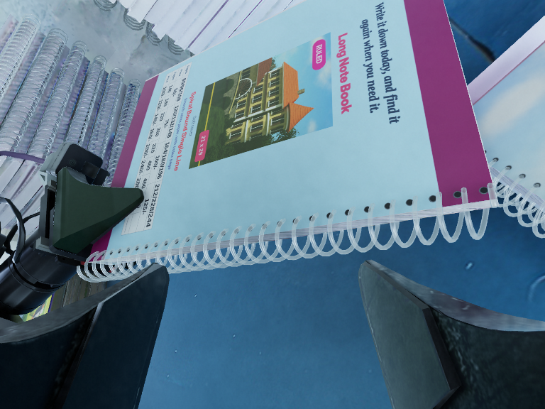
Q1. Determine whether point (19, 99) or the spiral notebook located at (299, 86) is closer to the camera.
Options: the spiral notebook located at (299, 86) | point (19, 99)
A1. the spiral notebook located at (299, 86)

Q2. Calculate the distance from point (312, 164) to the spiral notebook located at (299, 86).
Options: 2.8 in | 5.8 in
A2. 2.8 in

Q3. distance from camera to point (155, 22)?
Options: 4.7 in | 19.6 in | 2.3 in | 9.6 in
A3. 19.6 in

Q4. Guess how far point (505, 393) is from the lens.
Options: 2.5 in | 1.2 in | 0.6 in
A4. 2.5 in

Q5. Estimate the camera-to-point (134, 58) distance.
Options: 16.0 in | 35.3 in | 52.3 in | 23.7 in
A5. 35.3 in

